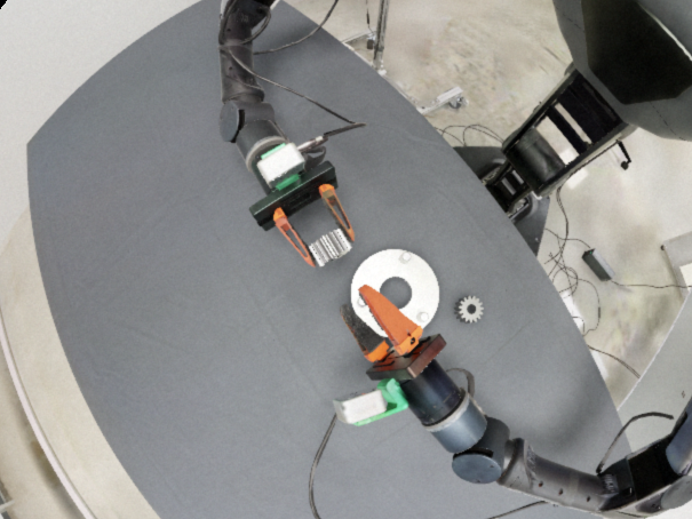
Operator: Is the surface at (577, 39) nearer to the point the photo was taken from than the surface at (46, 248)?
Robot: yes
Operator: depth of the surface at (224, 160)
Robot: 0.533 m
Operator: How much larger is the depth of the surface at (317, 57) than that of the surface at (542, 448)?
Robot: 0.175 m
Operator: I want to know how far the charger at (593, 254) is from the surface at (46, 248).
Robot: 2.184 m
